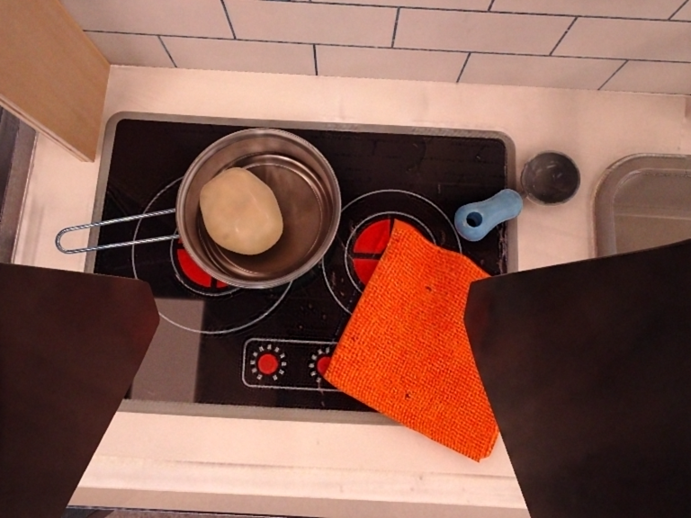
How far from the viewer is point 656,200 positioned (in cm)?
36.7

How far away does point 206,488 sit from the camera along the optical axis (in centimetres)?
28.9

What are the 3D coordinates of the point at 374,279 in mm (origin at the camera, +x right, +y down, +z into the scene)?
(18, 13, 301)

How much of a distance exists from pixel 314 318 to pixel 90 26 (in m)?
0.229

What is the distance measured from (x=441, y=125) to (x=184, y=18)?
0.577ft

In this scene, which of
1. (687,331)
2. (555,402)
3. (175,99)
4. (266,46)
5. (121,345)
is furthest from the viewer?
(175,99)

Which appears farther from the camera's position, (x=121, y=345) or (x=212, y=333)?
(x=212, y=333)

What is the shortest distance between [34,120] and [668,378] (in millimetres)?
310

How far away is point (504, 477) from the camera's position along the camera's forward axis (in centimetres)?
29.1

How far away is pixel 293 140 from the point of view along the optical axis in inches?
11.57

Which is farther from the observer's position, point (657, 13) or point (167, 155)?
point (167, 155)

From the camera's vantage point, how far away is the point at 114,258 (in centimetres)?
30.9

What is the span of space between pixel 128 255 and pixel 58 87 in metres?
0.106

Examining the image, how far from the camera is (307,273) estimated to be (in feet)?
1.011

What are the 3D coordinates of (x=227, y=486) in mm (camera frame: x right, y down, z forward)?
(-71, 137, 289)

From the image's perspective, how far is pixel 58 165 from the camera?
32.4 centimetres

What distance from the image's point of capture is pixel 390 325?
0.298 meters
